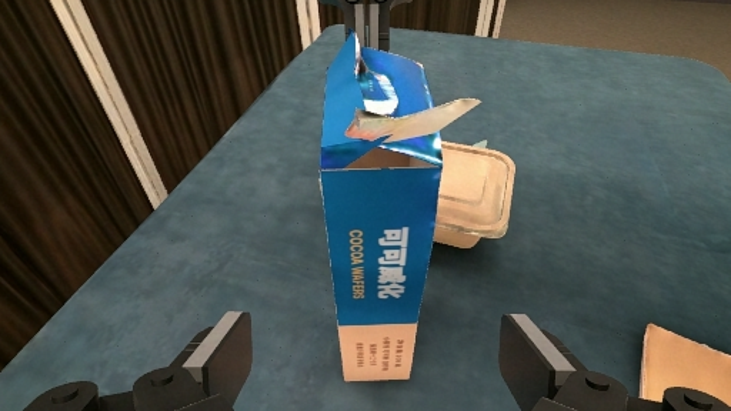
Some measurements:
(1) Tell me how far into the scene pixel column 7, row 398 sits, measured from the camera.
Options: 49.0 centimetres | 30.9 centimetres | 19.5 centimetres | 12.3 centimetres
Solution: 30.9 centimetres
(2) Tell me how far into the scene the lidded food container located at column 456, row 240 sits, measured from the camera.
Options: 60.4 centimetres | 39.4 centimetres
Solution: 39.4 centimetres
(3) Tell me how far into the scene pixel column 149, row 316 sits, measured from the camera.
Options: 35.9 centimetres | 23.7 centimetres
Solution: 35.9 centimetres
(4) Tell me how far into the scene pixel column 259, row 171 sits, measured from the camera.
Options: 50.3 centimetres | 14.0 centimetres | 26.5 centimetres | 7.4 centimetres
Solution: 50.3 centimetres
